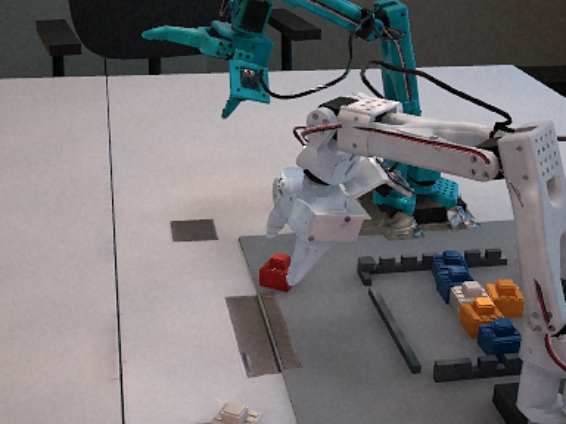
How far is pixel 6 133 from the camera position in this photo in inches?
52.62

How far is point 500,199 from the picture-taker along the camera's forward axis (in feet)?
3.77

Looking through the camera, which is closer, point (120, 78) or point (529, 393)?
point (529, 393)

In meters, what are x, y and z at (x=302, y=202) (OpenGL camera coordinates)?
(0.016, 0.008, -0.724)

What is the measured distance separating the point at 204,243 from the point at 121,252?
0.305 ft

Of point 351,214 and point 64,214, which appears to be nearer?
point 351,214

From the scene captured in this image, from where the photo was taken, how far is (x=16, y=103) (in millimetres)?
1468

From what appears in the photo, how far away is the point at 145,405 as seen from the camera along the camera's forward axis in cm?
73.8

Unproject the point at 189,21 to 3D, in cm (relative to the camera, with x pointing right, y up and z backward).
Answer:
(-25.3, 51.5, -240.9)

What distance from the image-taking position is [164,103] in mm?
1489

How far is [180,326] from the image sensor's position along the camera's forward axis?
852mm

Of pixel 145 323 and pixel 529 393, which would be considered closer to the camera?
pixel 529 393

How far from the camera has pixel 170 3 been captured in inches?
93.67

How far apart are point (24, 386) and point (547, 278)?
0.44 metres

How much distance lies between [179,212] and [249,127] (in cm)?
33.5

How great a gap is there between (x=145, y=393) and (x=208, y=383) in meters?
0.06

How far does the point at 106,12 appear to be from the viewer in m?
2.33
